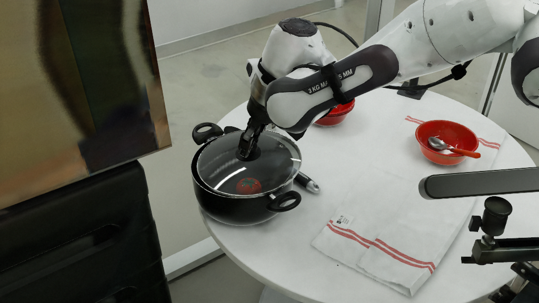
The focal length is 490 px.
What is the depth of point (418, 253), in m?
1.06
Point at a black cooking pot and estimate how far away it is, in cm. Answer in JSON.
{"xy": [222, 212], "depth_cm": 109.8}
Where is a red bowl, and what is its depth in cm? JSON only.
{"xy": [327, 121], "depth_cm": 141.1}
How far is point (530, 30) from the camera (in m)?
0.61
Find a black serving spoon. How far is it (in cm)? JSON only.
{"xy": [301, 176], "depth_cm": 123.2}
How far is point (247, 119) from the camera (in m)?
1.48
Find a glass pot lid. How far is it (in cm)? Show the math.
Position in the image: (234, 178)
Opposite edges: (196, 163), (301, 163)
Apparent size = 301 - 196 = 105 px
Physical size: about 24.5 cm
Distance from the camera = focal length * physical size / apparent size = 490 * 24.5 / 105 = 114.3 cm
